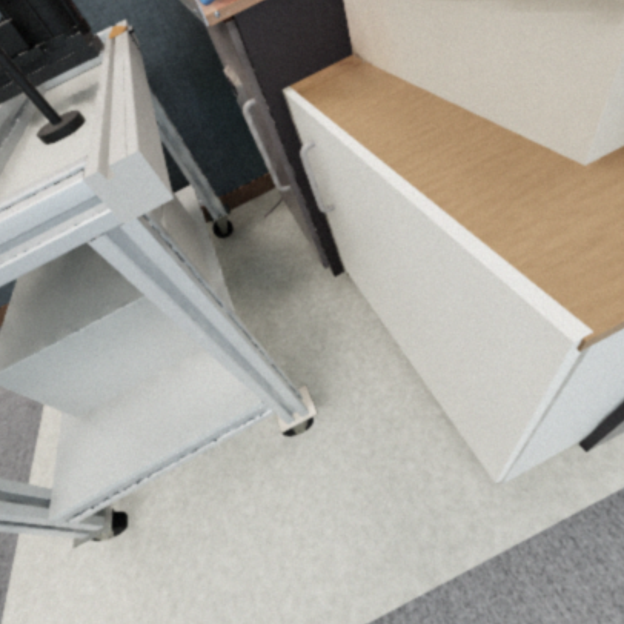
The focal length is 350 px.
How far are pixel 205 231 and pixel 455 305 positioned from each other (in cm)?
60.1

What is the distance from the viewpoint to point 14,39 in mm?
383

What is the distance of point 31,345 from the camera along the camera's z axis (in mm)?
456

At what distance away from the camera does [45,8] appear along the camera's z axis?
0.374m

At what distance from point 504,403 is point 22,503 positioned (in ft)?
1.969

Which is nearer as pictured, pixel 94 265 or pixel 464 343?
pixel 464 343

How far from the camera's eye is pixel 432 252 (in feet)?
0.952

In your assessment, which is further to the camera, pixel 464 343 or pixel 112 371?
pixel 112 371

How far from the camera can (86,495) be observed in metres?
0.505

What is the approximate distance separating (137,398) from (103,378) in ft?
0.199

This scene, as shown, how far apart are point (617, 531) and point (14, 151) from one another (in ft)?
3.003

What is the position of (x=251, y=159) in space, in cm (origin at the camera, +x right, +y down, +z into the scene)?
(-19.3, -49.8, 98.2)

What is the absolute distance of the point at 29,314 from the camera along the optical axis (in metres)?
0.494

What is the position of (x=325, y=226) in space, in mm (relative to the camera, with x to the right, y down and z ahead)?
(21, -199, 693)

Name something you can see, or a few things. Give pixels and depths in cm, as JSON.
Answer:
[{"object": "cupboard door", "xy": [468, 308], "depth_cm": 28.8}]

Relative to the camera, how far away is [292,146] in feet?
1.752

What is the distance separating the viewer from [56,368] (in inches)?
18.85
